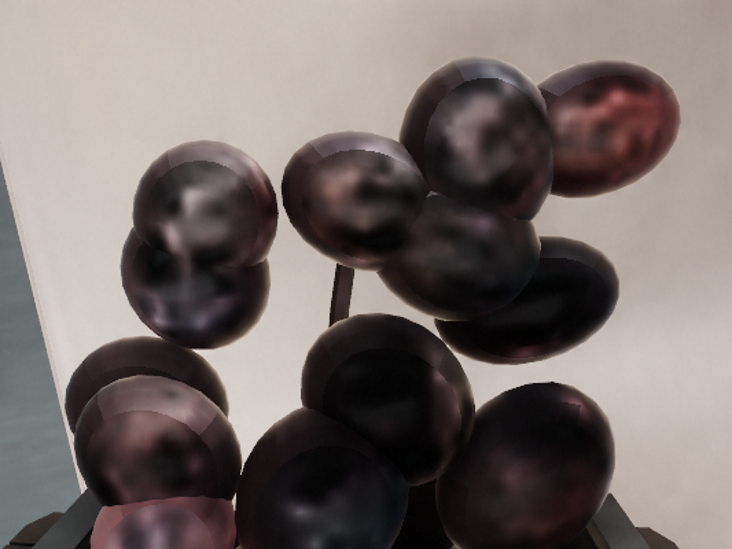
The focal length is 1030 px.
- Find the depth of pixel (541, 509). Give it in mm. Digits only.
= 121
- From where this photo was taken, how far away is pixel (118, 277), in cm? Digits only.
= 22.9
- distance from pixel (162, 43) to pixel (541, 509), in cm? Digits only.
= 14.3
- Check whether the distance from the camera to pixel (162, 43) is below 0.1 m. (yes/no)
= No.
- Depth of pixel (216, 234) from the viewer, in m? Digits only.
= 0.125
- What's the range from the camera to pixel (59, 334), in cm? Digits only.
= 23.1
